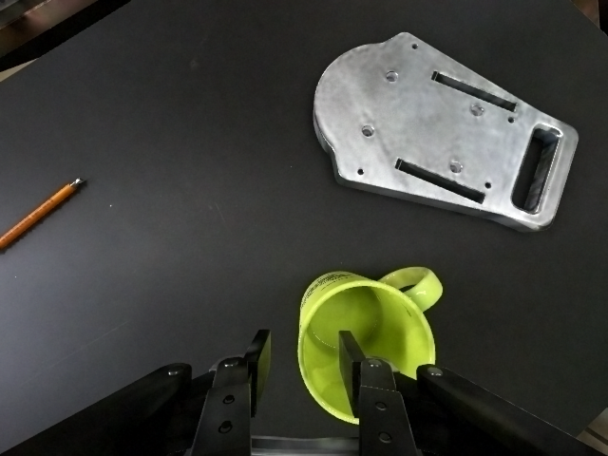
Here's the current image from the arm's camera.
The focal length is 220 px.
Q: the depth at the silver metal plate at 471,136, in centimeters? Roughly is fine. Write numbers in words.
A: twenty-three centimetres
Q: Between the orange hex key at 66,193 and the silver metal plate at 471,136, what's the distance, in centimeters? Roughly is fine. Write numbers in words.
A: forty-four centimetres
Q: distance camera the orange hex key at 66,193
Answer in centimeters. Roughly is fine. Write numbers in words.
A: twenty-four centimetres
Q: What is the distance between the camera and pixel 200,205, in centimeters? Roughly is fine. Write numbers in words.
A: twenty-four centimetres
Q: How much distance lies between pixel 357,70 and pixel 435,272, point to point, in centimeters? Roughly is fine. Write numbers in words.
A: twenty-four centimetres
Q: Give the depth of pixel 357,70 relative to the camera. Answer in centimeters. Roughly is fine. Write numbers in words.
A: twenty-four centimetres
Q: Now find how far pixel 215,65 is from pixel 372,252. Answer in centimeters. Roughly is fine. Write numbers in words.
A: twenty-nine centimetres
